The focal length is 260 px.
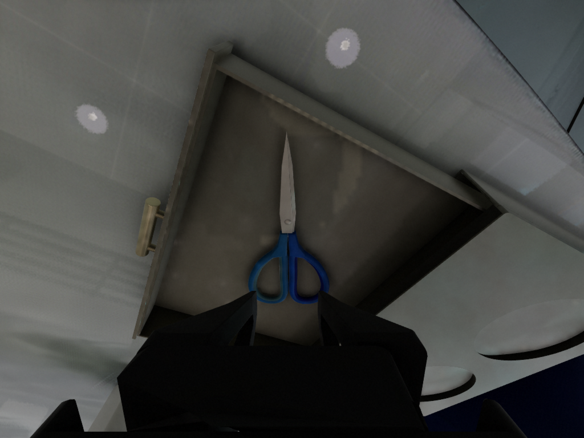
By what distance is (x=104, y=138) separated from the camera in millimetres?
155

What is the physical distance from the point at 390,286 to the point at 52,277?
29.2 centimetres

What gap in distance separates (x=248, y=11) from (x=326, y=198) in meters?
0.10

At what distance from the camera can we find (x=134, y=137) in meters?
0.15

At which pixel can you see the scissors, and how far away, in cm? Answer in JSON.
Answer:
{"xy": [287, 165], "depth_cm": 15.4}

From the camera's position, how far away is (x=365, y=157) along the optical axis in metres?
0.15

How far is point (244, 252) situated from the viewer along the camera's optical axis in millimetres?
205

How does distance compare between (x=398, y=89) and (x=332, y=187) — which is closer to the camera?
(x=398, y=89)

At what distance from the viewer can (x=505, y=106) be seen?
14.1cm

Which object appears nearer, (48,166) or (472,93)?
(472,93)

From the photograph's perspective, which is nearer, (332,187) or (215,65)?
(215,65)

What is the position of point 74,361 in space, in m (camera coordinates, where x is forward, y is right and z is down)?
(0.335, -0.275, 0.180)

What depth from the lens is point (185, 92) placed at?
0.14 m

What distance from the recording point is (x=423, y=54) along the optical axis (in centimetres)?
12.7

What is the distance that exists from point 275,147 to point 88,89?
102 millimetres

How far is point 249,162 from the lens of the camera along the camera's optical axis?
6.22 inches

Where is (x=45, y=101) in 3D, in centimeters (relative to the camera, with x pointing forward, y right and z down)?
(14.3, -13.3, -6.3)

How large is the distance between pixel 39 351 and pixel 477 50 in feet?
1.64
